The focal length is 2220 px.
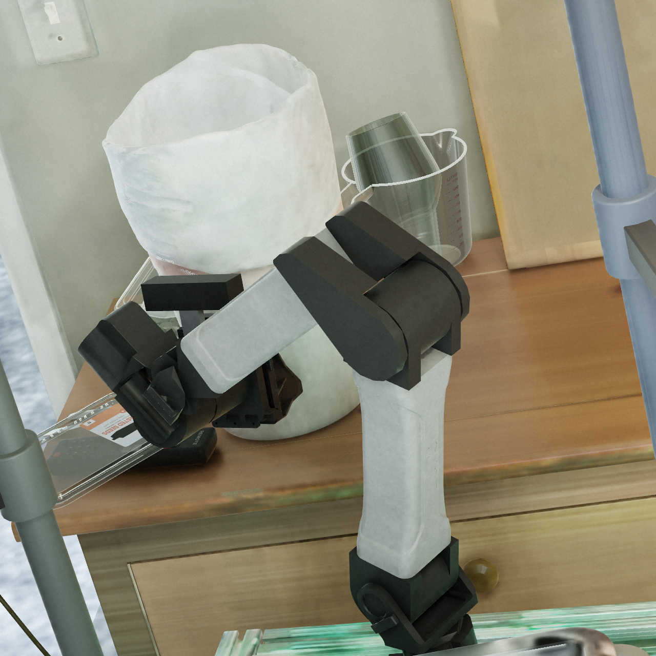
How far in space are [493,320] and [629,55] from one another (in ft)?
0.982

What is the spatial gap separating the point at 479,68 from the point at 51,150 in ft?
1.706

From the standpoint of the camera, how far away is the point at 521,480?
207.7 centimetres

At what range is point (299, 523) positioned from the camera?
2.134 m

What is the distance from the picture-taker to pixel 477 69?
2.263 m

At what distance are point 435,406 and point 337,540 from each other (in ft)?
1.529

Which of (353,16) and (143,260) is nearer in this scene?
(353,16)

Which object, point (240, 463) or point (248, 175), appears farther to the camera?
point (240, 463)

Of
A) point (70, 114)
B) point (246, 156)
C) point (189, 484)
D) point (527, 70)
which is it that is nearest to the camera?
point (246, 156)

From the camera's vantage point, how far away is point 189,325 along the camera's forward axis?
76.36 inches

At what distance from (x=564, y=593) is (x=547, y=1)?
1.931 feet

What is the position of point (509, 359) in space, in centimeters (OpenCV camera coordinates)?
(17.8, 3.0, 217.3)

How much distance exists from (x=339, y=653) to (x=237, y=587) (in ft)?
0.754

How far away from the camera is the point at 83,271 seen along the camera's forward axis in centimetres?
255.6

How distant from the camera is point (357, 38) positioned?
2.376 m

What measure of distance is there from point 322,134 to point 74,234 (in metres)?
0.571

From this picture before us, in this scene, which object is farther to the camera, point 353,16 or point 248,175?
point 353,16

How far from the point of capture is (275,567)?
7.090 feet

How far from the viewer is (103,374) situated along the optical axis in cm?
190.9

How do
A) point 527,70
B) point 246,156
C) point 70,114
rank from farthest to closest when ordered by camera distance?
point 70,114 > point 527,70 > point 246,156

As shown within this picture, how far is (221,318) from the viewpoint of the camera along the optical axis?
1.770 metres

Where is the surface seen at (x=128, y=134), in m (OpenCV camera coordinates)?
(-0.190, -0.185, 2.112)

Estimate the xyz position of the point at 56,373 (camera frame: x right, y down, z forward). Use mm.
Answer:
(-319, 53, 2607)
